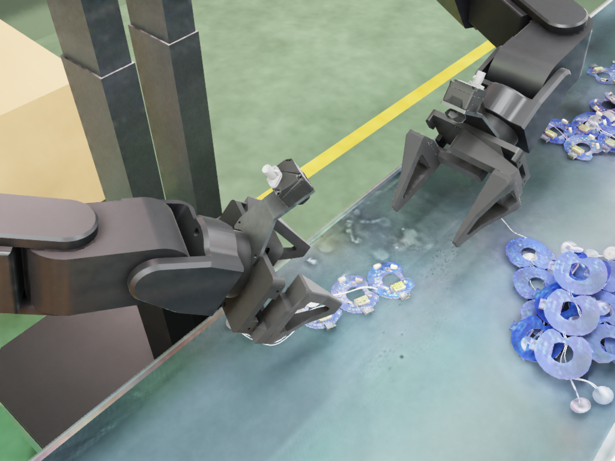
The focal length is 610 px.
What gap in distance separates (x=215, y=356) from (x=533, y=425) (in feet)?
0.966

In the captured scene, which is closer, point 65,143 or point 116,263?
point 116,263

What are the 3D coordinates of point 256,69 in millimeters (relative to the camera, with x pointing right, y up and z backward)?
(-196, 622, -2345)

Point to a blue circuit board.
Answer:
[367,300]

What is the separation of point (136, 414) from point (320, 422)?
163 mm

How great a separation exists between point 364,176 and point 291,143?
0.939 feet

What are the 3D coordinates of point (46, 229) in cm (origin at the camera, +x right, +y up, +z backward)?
(-17.1, 0.1, -39.9)

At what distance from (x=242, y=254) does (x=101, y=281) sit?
0.367ft

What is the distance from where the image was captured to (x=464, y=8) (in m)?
0.717

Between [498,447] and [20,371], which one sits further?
[20,371]

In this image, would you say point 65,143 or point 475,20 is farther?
point 65,143

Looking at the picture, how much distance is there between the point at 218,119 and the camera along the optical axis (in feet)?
6.948

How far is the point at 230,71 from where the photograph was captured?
7.658ft

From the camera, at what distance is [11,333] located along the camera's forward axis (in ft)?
4.903

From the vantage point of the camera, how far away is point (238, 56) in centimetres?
241.1

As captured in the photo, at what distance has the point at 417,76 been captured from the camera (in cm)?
231.8

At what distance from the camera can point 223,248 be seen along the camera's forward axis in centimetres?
46.6

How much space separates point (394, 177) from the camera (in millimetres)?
762
